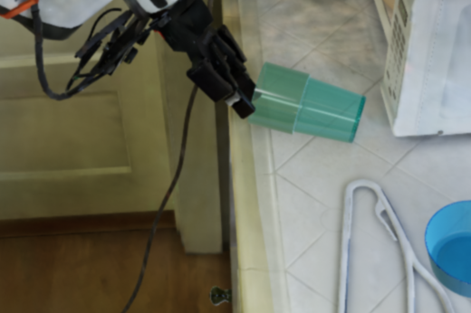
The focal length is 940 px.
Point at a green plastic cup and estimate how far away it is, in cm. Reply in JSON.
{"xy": [288, 100], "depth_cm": 122.5}
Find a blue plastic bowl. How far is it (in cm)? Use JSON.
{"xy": [465, 257], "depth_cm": 112.1}
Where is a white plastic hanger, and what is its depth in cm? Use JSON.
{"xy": [348, 205], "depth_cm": 118.8}
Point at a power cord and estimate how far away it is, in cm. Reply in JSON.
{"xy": [124, 309], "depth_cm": 183.0}
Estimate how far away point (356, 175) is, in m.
1.224
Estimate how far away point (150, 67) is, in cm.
197.3
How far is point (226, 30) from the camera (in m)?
1.261
